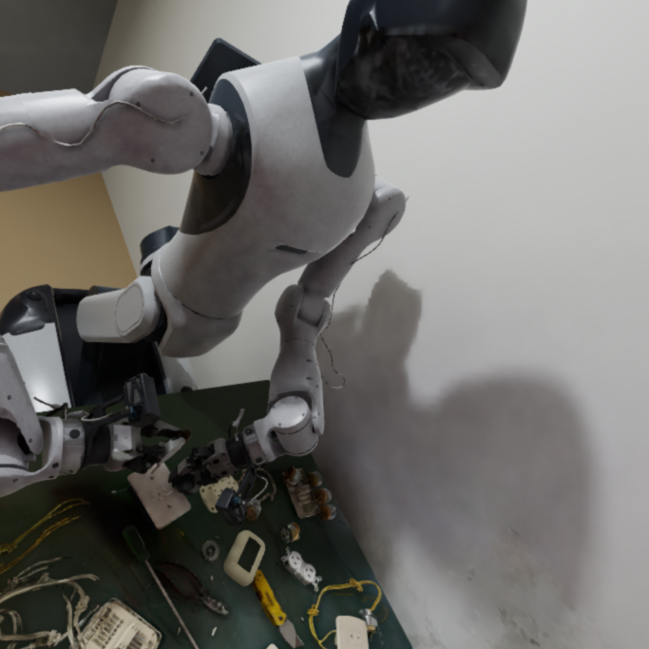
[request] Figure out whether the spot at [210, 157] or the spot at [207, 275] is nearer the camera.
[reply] the spot at [210, 157]
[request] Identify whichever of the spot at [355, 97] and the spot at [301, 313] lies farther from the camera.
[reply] the spot at [301, 313]
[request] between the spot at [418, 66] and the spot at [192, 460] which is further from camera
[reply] the spot at [192, 460]
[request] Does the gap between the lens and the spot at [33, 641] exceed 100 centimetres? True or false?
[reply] false
